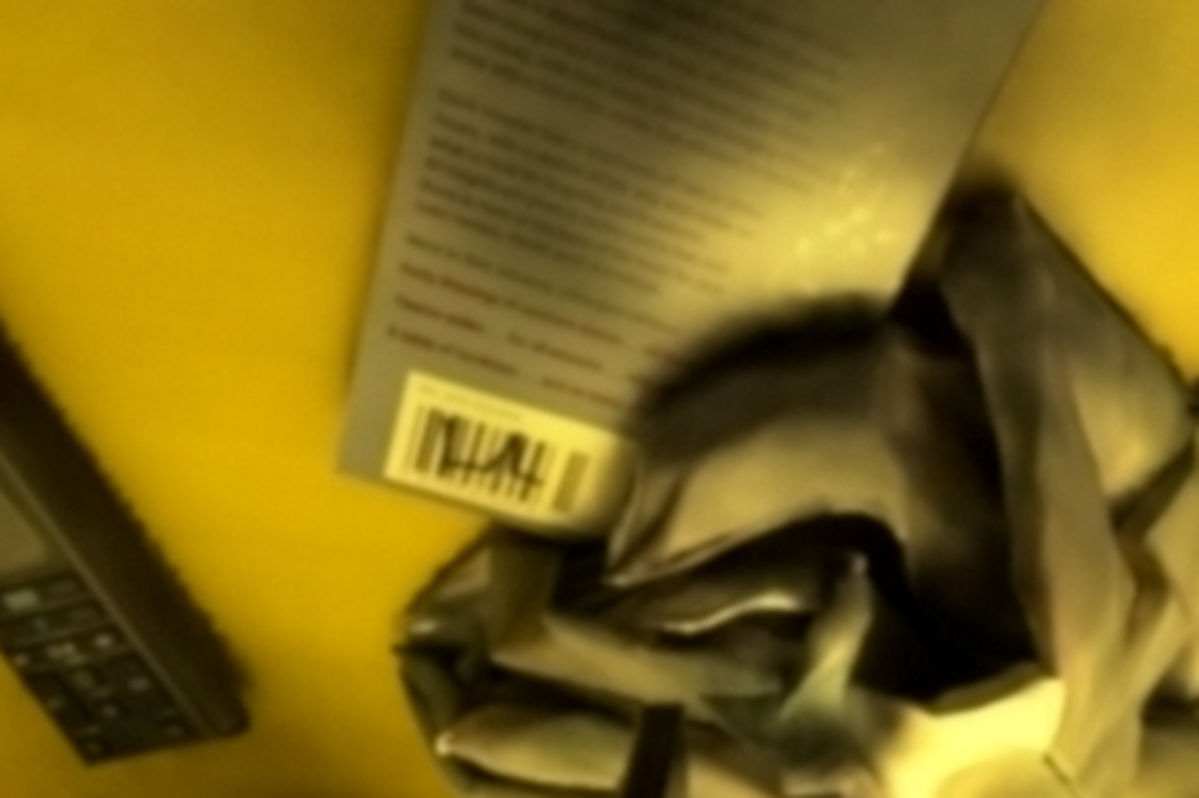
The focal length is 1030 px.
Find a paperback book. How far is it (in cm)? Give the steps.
Pixel: (706, 85)
Opposite edges: (416, 78), (944, 199)
Span in pixels = √((944 − 416)² + (199 − 78)²) = 542 px
Physical span ≈ 10.7 cm
Depth = focal length × physical span / span in pixels = 1030 × 10.7 / 542 = 20.3 cm
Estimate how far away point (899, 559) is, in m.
0.239
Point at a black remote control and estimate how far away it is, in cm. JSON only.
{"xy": [12, 484], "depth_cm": 25.5}
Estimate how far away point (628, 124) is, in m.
0.204
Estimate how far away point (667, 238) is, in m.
0.217
